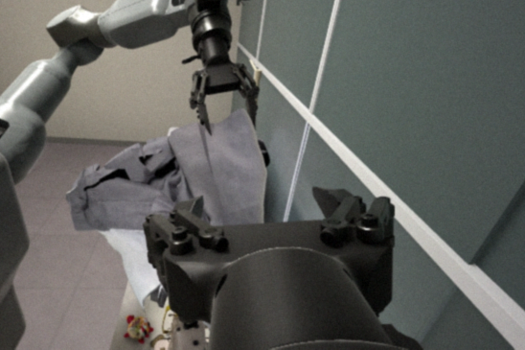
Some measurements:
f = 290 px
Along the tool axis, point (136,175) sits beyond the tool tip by 22.1 centimeters.
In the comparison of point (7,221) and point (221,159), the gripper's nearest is point (221,159).
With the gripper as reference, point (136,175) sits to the left.
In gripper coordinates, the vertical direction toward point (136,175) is down.
